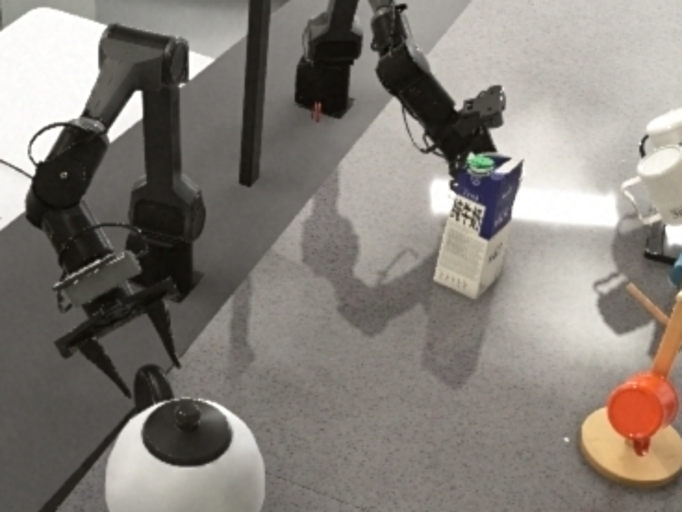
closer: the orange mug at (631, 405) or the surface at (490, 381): The orange mug at (631, 405).
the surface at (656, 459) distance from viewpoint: 155 centimeters.
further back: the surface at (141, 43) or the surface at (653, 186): The surface at (653, 186).
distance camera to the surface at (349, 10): 215 centimeters.
